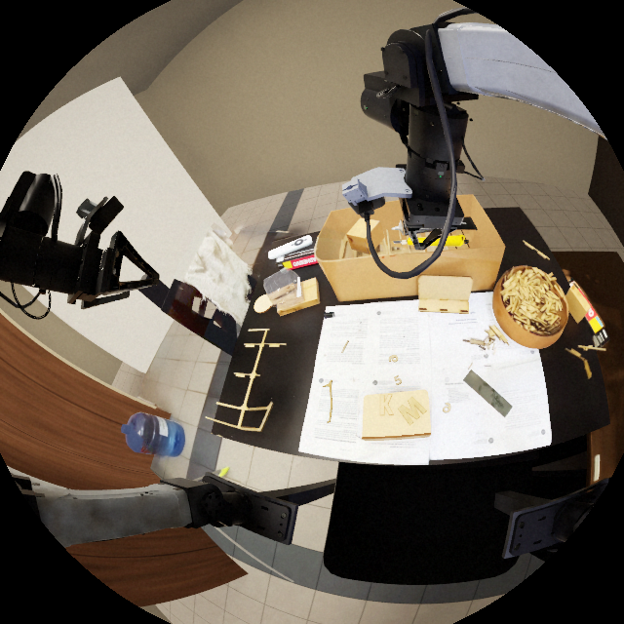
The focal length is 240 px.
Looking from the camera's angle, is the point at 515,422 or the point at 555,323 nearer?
the point at 515,422

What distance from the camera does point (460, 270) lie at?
354 mm

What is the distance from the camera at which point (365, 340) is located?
422 mm

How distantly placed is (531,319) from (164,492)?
60.9 centimetres

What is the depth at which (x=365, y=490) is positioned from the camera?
19.58 inches

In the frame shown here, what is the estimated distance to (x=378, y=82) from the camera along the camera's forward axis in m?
0.155

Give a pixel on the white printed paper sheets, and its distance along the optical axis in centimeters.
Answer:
(381,325), 42.7 centimeters

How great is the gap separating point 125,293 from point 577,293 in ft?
2.563

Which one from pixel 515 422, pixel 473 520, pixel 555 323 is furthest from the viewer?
pixel 473 520

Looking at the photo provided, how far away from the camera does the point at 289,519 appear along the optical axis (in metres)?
0.271

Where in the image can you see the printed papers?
[507, 368]

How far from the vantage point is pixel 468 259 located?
0.330 meters

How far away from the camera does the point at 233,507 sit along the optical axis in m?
0.264

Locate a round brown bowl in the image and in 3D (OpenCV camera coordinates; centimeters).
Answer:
[500, 314], at (31.6, 0.4, 30.7)

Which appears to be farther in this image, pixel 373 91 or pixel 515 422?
pixel 515 422

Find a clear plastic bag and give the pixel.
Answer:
(280, 283)

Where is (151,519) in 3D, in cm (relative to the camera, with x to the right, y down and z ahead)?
(-18.3, 23.6, 14.8)

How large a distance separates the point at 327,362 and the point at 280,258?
31.7 cm

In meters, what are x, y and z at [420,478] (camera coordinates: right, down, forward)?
(0.284, 0.434, 0.463)

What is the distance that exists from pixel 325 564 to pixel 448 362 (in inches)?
25.80

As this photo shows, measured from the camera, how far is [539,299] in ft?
0.967
